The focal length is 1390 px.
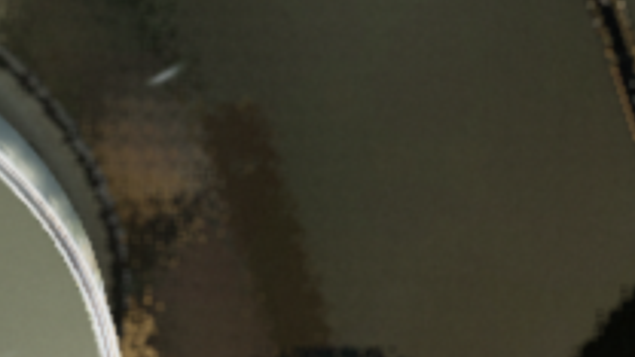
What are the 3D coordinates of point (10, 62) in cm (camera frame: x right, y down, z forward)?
(-7.9, -3.0, 35.5)

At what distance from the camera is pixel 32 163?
1.173 ft

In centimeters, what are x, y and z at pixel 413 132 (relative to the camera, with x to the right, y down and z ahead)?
(2.5, -1.2, 37.5)

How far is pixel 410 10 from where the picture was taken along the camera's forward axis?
36.1 centimetres

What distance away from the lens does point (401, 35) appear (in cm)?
36.4

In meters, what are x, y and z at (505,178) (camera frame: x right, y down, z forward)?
(0.050, 0.000, 0.383)

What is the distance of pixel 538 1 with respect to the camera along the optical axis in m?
0.364

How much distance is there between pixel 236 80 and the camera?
0.364 meters

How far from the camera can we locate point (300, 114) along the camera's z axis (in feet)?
1.212

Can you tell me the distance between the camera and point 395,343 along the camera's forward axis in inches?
15.80

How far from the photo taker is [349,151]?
1.231ft

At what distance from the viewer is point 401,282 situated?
39.3 centimetres

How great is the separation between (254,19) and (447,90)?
5.4cm

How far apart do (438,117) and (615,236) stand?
0.205ft
